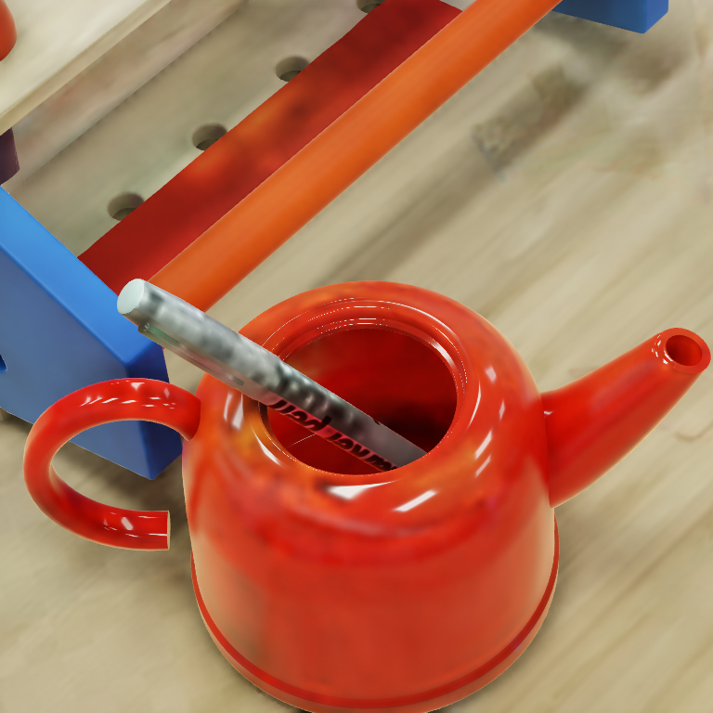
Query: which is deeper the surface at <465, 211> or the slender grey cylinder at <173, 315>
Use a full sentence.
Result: Ranking the surface at <465, 211> and the slender grey cylinder at <173, 315> by depth, the farther comes out as the surface at <465, 211>.
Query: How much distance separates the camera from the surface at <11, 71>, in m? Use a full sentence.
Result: The picture puts the surface at <11, 71> at a depth of 0.715 metres.
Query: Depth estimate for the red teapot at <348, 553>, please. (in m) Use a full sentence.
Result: The range from the camera to the red teapot at <348, 553> is 0.659 metres.
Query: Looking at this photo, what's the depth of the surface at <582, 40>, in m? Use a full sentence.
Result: From where the picture was taken, the surface at <582, 40> is about 0.873 metres away.
